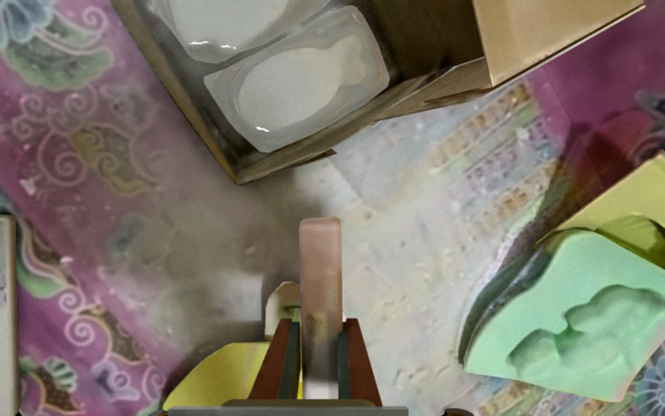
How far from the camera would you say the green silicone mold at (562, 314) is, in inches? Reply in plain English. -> Measured from the camera, the green silicone mold at (562, 314) is 11.1 in away.
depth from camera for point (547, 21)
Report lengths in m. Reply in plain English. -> The camera sees point (547, 21) at a depth of 0.125 m.
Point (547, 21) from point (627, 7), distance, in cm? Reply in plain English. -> The distance separating point (547, 21) and point (627, 7) is roughly 2.6 cm.
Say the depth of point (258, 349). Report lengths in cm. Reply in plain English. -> The distance between the lens and point (258, 349) is 24.9 cm.
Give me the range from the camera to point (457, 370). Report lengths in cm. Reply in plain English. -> The camera sees point (457, 370) at a depth of 30.0 cm.
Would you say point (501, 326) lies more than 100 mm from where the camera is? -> Yes.
